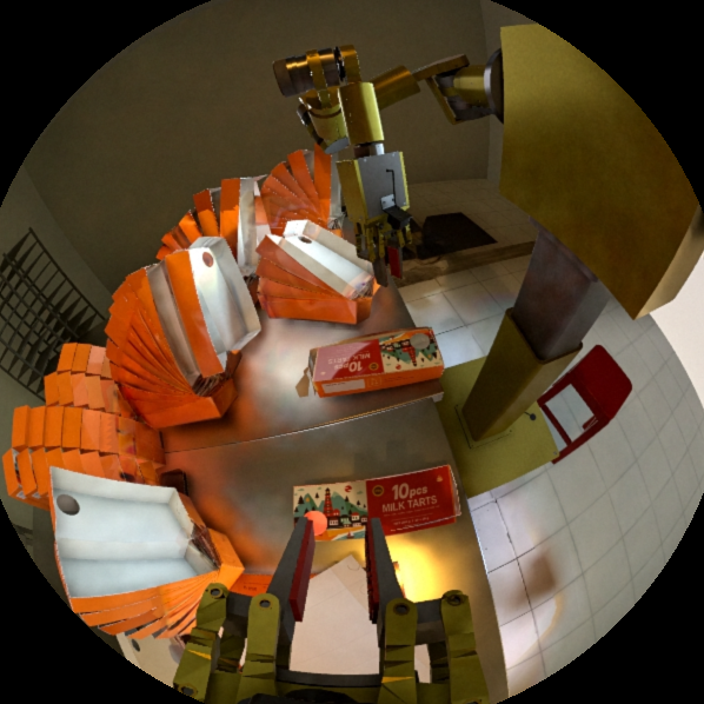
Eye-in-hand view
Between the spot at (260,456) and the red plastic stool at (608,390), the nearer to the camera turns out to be the spot at (260,456).
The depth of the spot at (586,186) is 16 cm.
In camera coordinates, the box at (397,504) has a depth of 34 cm.
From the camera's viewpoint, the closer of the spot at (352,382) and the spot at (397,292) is the spot at (352,382).
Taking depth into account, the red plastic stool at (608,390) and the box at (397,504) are 91 cm apart.
